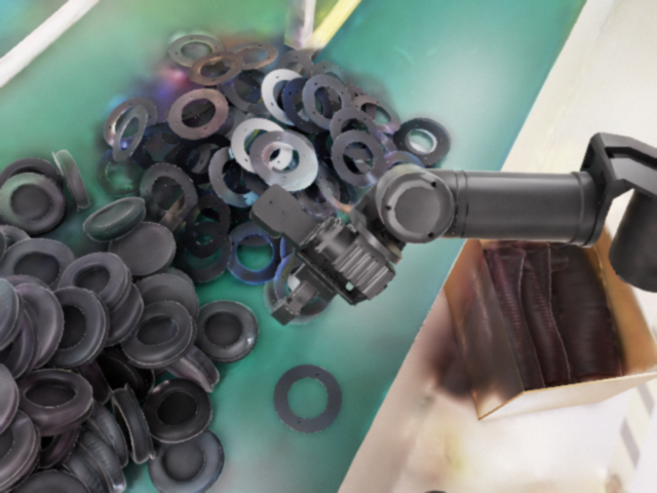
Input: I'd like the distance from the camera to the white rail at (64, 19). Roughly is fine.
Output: 113 cm
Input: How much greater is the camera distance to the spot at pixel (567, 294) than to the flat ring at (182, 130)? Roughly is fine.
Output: 68 cm
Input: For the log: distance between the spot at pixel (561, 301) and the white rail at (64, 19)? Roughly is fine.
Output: 134 cm
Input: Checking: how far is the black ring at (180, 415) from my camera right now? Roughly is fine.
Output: 82 cm
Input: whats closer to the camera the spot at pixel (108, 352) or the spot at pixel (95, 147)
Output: the spot at pixel (108, 352)
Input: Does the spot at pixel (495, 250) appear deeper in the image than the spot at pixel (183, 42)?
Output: yes
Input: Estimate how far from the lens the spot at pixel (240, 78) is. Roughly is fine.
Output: 106 cm
